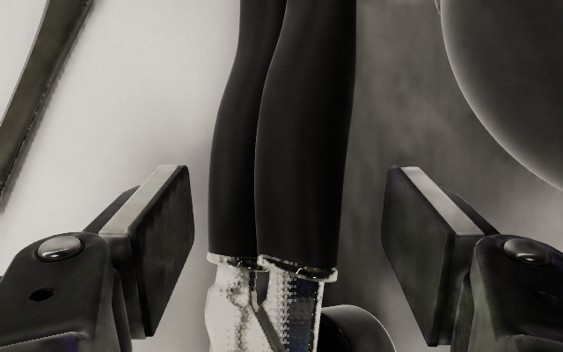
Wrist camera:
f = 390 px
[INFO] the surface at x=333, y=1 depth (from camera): 9.1 centimetres.
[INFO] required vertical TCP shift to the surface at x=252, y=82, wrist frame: Up 2.8 centimetres.
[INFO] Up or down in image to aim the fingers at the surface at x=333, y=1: Up.
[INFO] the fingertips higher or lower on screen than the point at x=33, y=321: Higher.
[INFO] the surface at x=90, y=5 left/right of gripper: Left.
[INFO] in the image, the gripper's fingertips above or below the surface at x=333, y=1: Below.
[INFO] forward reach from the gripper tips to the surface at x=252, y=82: 1.9 centimetres.
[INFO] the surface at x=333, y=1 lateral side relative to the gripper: Right.
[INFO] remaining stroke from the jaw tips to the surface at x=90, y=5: 7.0 centimetres.
